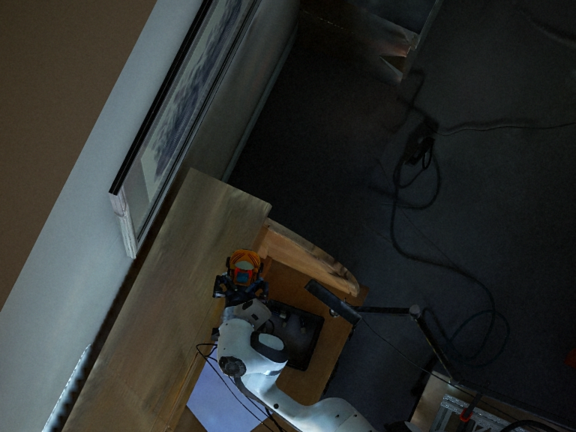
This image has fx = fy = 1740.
Input: Does the point at x=286, y=192 lie beyond 3m of the camera? Return a boolean.
Output: True
Input: Tell me how far into the scene the point at x=276, y=125 sits, measured from the camera. Use m. Number only.
Output: 5.88
Input: Need depth of the point at x=308, y=189 from the camera. Use m. Number only.
Output: 5.84
Input: Guess how far the point at x=424, y=46 is from the lens. Use m. Number only.
Output: 5.96
Input: Checking: how far is the point at x=523, y=331 from my camera right now in m? Number only.
Output: 5.76
Input: Give me the depth of the point at x=379, y=150. Use m. Number only.
Output: 5.88
Input: what is distance of the point at x=533, y=130 to the camera
Use m. Number only.
Output: 5.91
